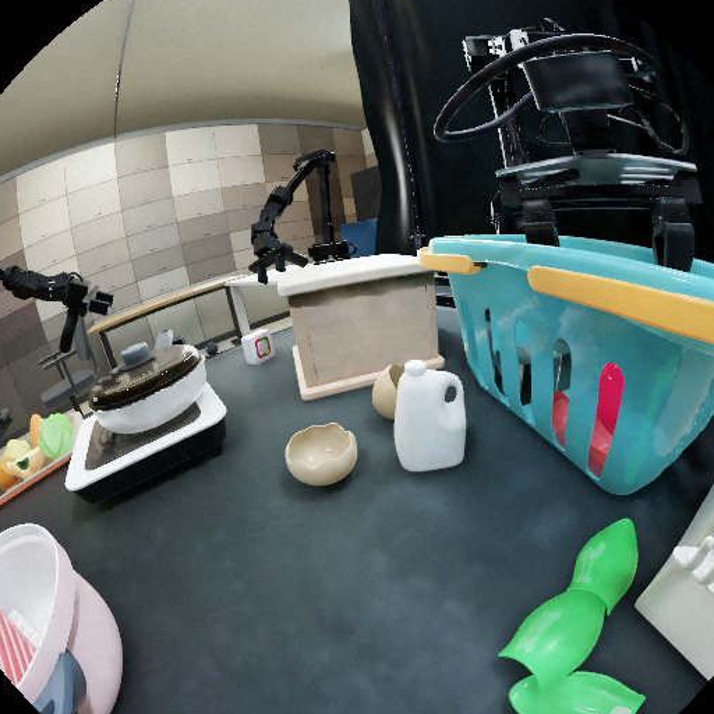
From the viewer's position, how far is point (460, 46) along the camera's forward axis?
43.4 cm

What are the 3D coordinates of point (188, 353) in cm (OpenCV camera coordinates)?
(-13.8, -0.5, 23.6)

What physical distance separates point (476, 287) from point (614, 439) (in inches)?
5.02

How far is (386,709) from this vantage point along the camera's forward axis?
0.06 m

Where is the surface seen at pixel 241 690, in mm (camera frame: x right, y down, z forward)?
(-47, 132, 69)

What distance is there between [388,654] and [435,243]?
9.49 inches

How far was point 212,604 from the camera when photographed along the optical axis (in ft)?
0.36

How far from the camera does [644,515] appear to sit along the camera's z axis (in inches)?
4.26

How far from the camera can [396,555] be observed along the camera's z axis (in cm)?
13.2

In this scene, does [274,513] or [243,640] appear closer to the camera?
[243,640]

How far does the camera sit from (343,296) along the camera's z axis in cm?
27.3

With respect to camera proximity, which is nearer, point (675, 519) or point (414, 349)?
point (675, 519)

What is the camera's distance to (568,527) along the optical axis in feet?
0.40

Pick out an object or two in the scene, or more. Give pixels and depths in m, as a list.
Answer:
- beige broken eggshell [307, 455]: 0.207 m
- teal basket [682, 340]: 0.060 m
- wooden box [386, 301]: 0.284 m
- white container [421, 419]: 0.170 m
- husk leaf [529, 695]: 0.052 m

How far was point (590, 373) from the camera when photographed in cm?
11.9

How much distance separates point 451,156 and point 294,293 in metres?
0.58

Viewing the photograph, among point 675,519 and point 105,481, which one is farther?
point 105,481

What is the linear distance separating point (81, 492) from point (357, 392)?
10.03 inches
